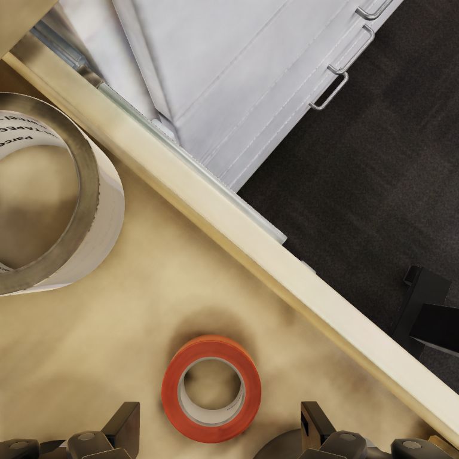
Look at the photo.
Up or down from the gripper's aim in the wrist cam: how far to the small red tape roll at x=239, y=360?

Offset is 21 millimetres up.

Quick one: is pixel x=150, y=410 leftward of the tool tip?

yes

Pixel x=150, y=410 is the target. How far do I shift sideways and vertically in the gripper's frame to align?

Go 40 millimetres to the left and 11 millimetres down.

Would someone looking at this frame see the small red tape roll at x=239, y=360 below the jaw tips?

No.

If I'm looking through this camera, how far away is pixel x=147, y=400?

Roughly 215 millimetres.

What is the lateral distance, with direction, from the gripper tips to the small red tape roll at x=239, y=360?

That's 10 millimetres to the right.

